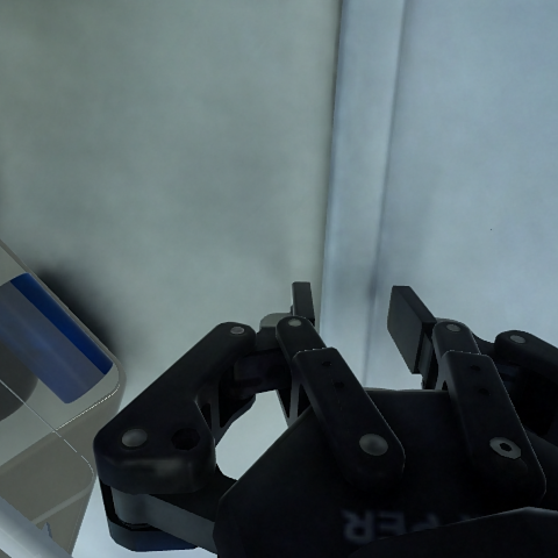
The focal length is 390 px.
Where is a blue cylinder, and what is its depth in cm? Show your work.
Position in the image: (34, 285)
Edges: (18, 275), (110, 368)
Size in pixels = √((110 - 18)² + (368 - 275)²) = 131 px
Physical size ≈ 6.1 cm
Distance = focal length × physical size / size in pixels = 390 × 6.1 / 131 = 18.2 cm
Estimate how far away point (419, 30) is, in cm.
15.6
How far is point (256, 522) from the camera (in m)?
0.066
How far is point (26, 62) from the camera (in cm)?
16.7
